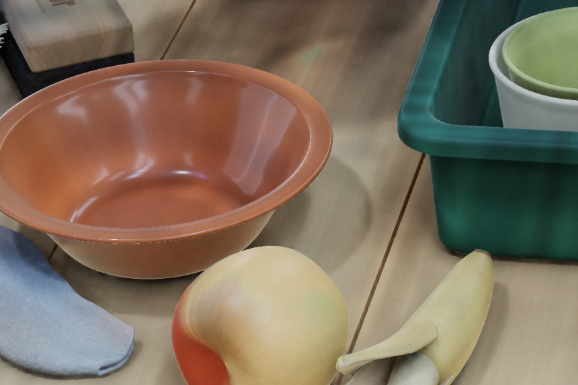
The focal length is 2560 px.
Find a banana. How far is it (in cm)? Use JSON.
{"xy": [468, 292], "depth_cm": 108.6}
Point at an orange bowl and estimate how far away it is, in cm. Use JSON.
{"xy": [136, 146], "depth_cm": 122.9}
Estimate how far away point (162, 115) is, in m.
1.230
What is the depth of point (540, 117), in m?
1.136
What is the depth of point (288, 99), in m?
1.197
